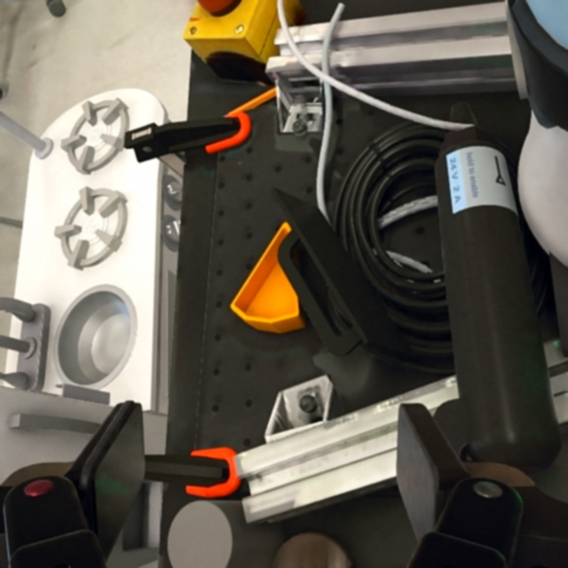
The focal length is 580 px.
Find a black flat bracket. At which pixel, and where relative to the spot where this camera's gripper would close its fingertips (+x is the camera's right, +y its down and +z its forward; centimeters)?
[390,336], offset (6.3, -0.8, 17.2)

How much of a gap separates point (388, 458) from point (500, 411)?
80 mm

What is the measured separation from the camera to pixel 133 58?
1777 mm

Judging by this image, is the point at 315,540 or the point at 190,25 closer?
the point at 315,540

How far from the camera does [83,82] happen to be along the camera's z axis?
186.0 centimetres

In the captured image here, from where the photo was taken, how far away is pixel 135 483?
143 mm

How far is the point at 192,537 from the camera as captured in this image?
0.33 m

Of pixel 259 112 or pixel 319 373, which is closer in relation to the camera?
pixel 319 373

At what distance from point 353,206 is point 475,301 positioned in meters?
0.13

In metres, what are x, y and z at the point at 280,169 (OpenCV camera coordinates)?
(-0.003, -0.089, 0.455)

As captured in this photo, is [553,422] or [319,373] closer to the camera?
[553,422]

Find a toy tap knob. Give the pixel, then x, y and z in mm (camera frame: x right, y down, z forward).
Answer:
(11, 379), at (-405, 141, 867)

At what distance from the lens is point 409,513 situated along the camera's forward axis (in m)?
0.13

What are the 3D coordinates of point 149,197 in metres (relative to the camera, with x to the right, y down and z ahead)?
(-0.211, -0.136, 0.916)

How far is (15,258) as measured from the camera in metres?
1.75

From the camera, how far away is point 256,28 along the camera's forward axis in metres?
0.46

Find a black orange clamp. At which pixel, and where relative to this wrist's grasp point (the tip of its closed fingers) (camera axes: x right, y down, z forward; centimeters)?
(239, 123), offset (-3.3, -16.9, 32.3)

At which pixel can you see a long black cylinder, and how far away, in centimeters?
[522,398], 24.7 centimeters

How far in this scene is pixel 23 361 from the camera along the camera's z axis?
2.992 feet

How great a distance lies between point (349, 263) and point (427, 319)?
60mm

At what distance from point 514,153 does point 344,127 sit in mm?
126
